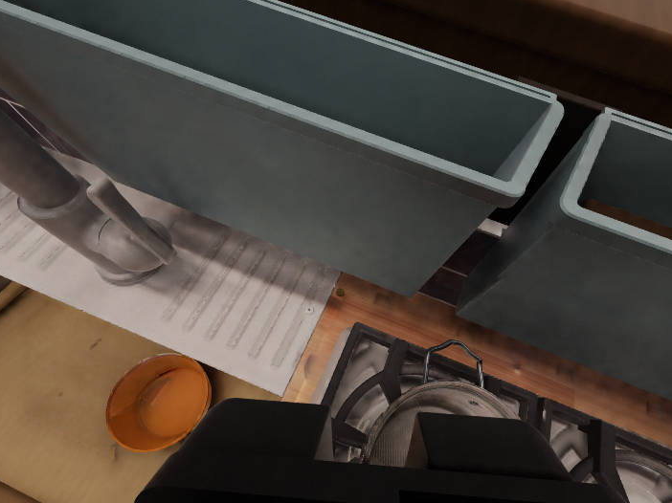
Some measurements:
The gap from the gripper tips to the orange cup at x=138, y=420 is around 24.1 cm.
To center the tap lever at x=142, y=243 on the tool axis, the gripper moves 13.6 cm to the left and 9.8 cm up.
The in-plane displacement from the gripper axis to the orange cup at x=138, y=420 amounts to 21.0 cm to the left and 7.1 cm down.
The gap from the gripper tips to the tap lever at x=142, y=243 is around 17.7 cm.
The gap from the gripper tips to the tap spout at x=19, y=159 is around 22.2 cm.
